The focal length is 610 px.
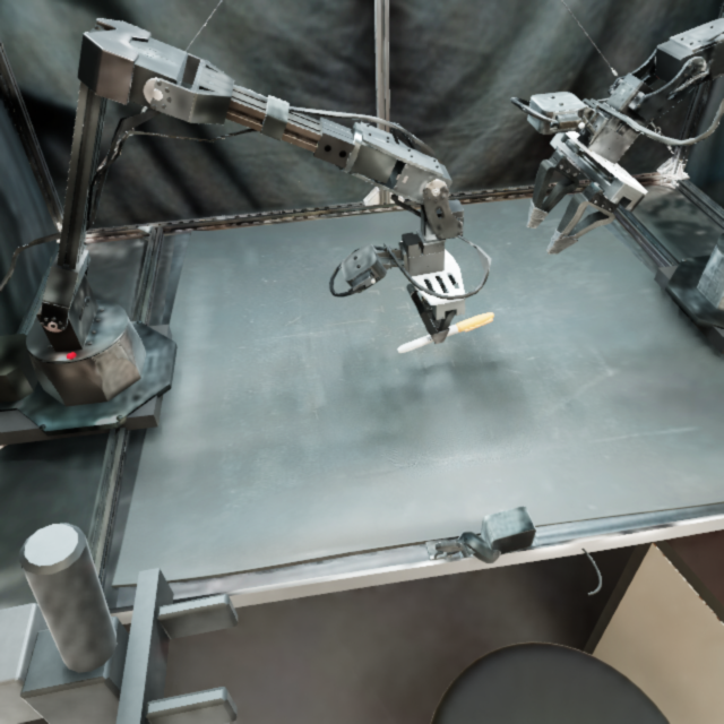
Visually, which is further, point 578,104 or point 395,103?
point 395,103

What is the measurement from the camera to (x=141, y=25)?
37.08 inches

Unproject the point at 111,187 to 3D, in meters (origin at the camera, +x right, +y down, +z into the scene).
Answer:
(-0.457, -0.319, 1.104)

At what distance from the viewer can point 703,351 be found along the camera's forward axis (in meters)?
0.865

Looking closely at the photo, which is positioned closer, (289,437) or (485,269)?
(485,269)

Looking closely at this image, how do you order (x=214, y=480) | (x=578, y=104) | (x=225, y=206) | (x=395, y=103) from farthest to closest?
(x=225, y=206) > (x=395, y=103) > (x=214, y=480) > (x=578, y=104)

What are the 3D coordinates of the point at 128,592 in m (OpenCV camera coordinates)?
(-0.241, 0.238, 0.625)

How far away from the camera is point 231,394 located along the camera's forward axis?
832 mm

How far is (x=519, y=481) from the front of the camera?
27.92 inches

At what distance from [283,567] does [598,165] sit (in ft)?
3.322

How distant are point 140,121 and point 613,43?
2.831 ft

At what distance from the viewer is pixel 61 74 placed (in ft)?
3.184

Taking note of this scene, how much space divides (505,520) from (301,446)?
0.271 m

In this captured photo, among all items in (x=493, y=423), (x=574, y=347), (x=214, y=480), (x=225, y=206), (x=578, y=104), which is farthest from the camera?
(x=225, y=206)

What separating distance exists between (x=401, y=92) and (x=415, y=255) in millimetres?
485

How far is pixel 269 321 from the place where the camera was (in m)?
0.948

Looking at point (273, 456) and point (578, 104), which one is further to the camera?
point (273, 456)

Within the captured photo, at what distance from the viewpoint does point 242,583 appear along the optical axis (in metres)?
0.628

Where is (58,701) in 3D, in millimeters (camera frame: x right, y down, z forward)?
(-140, 156, 278)

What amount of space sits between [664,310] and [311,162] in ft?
2.171

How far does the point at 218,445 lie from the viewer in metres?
0.765

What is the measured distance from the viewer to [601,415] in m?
0.780

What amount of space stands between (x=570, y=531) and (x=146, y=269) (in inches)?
30.87
